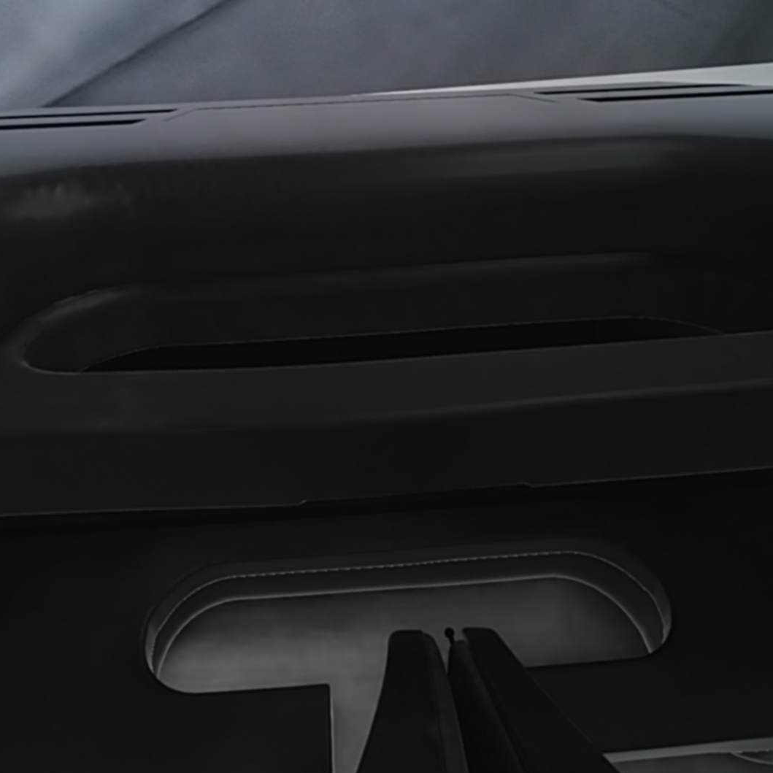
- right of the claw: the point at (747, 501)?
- Yes.
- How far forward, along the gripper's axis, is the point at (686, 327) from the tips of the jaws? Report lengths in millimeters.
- 123mm.
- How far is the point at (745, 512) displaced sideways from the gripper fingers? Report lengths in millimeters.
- 67mm to the right.
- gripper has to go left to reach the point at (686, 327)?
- No.
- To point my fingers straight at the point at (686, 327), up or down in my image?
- Up.
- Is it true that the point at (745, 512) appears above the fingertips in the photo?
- Yes.
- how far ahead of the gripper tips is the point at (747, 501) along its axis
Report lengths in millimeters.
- 41mm.
